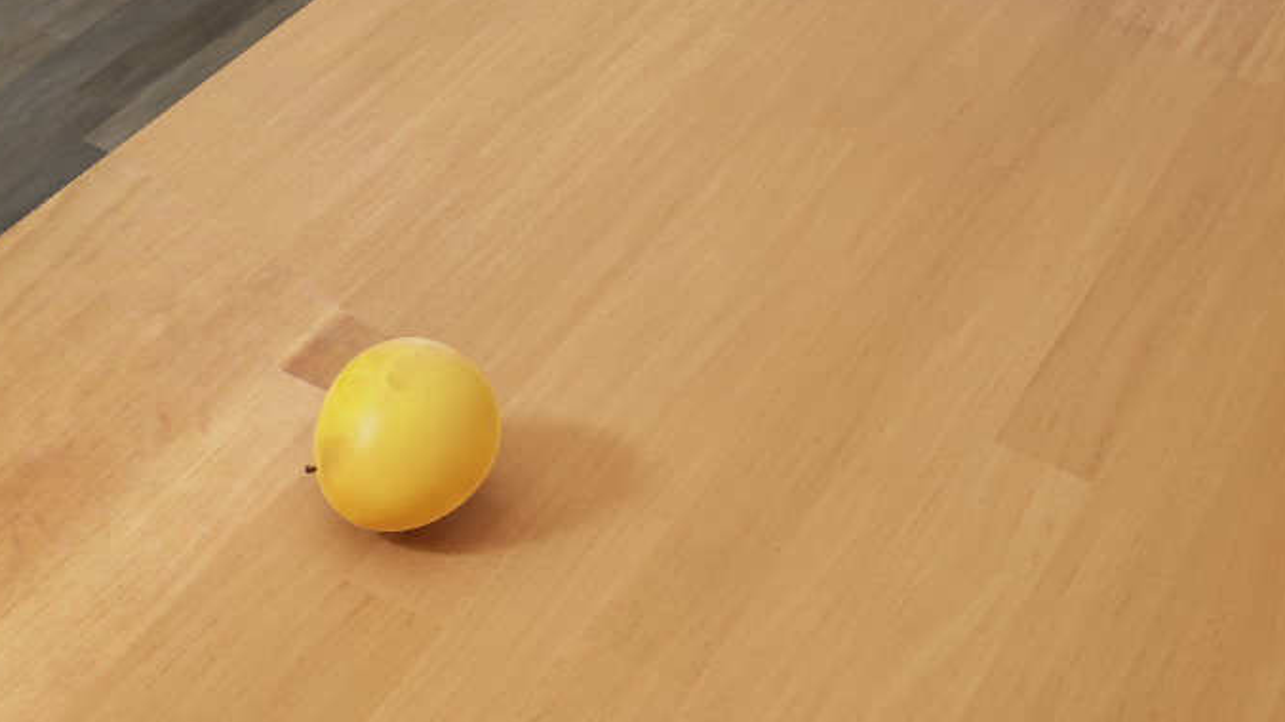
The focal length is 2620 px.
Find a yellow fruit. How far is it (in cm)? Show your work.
Location: (419, 395)
Edges: (333, 506), (473, 365)
Span in pixels = sqrt((473 - 333)**2 + (506 - 365)**2) = 199 px
True span ~ 8.2 cm
Depth = focal length * true span / span in pixels = 2620 * 8.2 / 199 = 108.0 cm
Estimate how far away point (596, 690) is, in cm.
103.5
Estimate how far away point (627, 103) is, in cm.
140.1
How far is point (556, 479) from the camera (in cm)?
113.9
